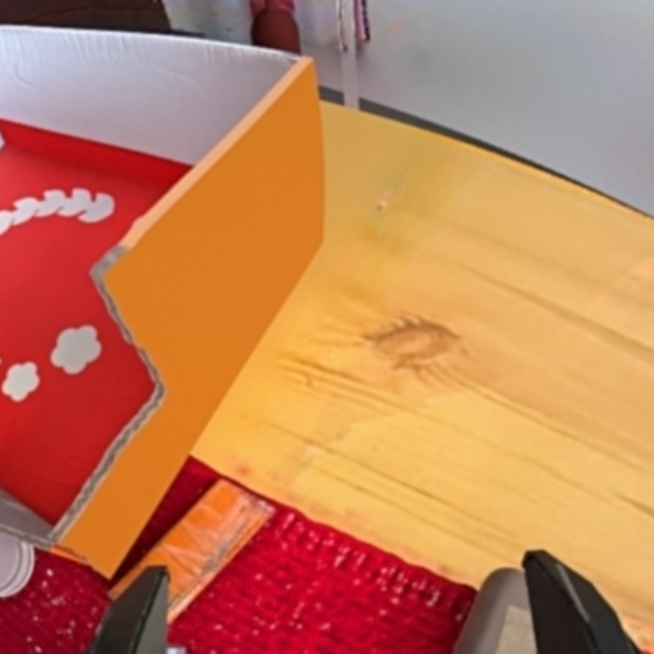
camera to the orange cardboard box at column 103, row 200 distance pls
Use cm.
Depth: 33.5 cm.
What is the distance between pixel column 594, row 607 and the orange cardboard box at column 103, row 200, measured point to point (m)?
That's roughly 0.342 m.
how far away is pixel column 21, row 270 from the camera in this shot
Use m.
Somewhere near 0.307 m.
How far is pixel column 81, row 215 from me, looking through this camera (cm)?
32.9 cm, roughly.
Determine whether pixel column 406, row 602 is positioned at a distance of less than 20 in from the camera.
yep
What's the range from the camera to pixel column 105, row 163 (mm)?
Estimated at 339 mm.
